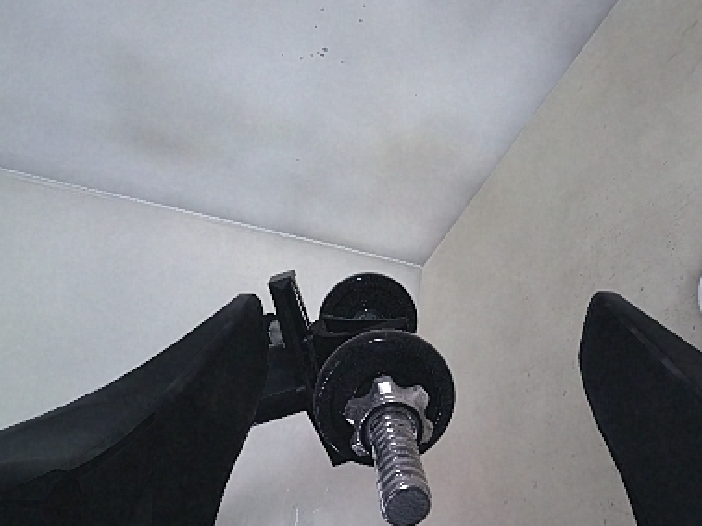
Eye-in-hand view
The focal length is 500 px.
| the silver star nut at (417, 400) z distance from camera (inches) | 12 |
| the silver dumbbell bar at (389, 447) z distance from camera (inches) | 10 |
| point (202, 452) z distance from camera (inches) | 4 |
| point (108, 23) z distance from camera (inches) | 28 |
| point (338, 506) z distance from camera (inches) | 37 |
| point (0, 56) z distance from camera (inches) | 32 |
